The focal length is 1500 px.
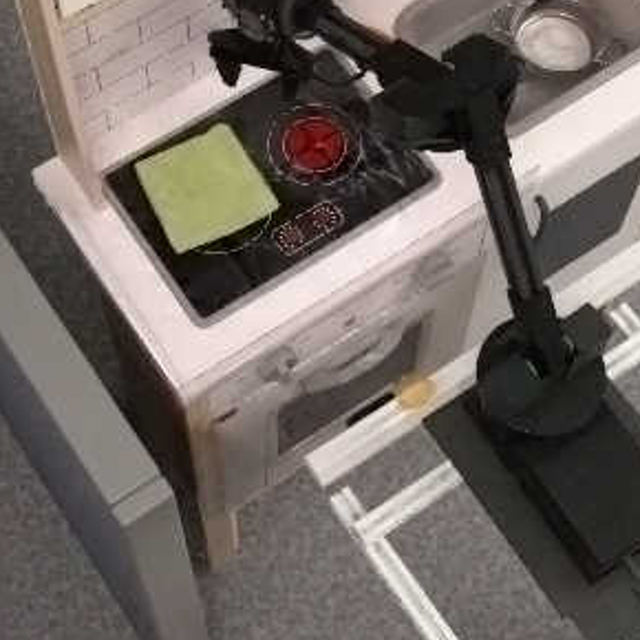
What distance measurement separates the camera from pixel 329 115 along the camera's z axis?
1.461 m

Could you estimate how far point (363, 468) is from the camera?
1.992 m

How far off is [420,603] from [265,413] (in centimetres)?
30.9

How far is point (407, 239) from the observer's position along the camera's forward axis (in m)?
1.412

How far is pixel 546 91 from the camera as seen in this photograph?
1.555m

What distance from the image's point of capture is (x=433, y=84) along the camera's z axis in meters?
1.055

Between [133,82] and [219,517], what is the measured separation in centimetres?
56.8

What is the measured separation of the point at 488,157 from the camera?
1.060 meters

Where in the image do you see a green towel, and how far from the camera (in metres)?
(193, 179), 1.421 metres

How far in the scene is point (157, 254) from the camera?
1.397 meters

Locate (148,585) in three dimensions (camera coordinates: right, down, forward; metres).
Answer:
(-0.135, 0.209, 1.196)

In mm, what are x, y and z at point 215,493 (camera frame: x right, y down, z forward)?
(-116, 190, 1662)

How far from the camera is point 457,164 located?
56.92 inches

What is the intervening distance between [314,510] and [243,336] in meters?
0.645

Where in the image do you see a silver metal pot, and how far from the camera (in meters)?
(570, 45), 1.578 meters
